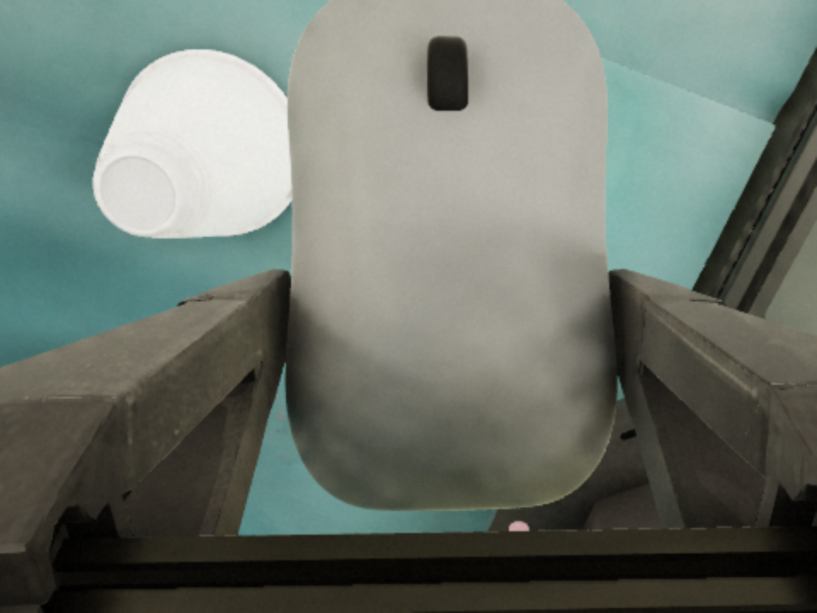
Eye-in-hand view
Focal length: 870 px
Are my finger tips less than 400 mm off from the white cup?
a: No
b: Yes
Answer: b
